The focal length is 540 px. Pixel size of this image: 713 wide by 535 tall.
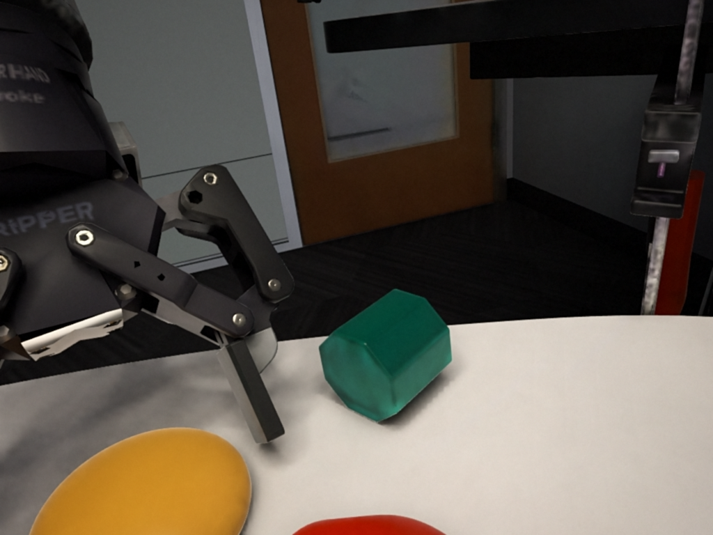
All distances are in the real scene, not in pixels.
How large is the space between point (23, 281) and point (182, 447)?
3.01 inches

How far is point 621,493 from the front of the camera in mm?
173

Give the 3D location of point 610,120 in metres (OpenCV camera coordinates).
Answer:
(0.825, -0.475, 1.754)

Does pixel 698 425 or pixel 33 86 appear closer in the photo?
pixel 33 86

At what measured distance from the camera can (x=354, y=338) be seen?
20.2 centimetres

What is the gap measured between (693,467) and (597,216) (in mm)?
1902

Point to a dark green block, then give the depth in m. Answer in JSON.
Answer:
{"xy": [393, 359], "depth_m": 0.201}

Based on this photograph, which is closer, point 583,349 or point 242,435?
point 242,435

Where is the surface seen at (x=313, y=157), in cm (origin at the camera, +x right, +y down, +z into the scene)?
(-16.4, -42.2, 206.7)

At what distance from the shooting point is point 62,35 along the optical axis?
0.634ft

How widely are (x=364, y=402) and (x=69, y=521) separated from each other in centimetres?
10.6

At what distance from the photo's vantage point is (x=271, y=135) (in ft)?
6.50

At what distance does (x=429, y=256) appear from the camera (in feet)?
6.52

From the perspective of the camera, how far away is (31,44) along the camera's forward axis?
0.18 m

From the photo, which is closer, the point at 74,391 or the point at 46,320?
the point at 46,320

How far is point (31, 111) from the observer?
17.0cm

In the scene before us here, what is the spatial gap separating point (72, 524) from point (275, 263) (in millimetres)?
106

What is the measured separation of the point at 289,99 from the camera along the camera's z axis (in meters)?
1.96
